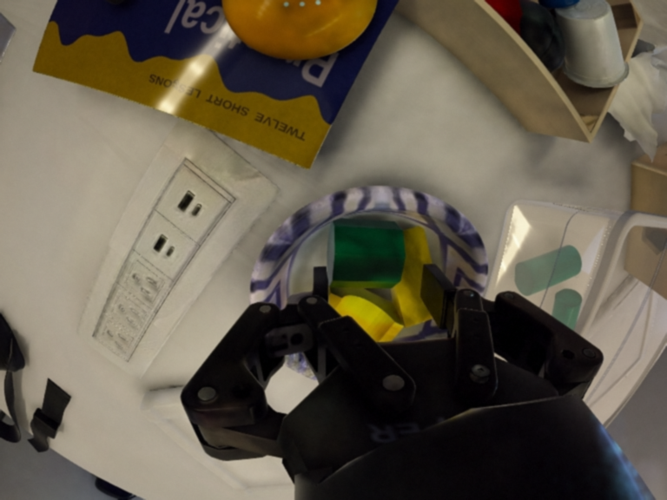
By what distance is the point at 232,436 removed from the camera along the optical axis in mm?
69

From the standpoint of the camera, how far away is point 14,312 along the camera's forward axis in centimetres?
19.6

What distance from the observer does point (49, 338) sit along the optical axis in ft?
0.697

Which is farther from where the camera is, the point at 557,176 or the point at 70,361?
the point at 70,361

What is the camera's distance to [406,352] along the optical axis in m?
0.092

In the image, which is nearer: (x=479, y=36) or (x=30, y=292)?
(x=479, y=36)

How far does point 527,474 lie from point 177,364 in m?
0.276

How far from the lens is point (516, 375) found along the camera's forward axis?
0.076 meters

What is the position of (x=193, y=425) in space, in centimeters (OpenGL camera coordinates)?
(-4.0, -5.1, -7.1)

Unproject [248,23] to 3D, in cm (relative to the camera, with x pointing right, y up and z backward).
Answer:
(-3.4, 9.1, -9.4)

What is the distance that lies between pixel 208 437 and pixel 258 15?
0.147 metres

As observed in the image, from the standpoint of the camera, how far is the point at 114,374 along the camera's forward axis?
0.775ft

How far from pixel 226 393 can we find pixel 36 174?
0.241 m

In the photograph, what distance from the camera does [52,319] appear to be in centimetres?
20.4

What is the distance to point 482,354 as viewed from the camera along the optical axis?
0.261 feet

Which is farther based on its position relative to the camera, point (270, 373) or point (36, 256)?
point (36, 256)

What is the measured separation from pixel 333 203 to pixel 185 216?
0.101m

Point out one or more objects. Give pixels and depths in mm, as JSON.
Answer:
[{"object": "white power sockets", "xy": [224, 196], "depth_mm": 179}, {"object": "white cylinder", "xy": [579, 26], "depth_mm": 93}, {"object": "black fabric bag", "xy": [7, 341], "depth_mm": 192}, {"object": "green block", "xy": [370, 253], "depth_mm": 162}]
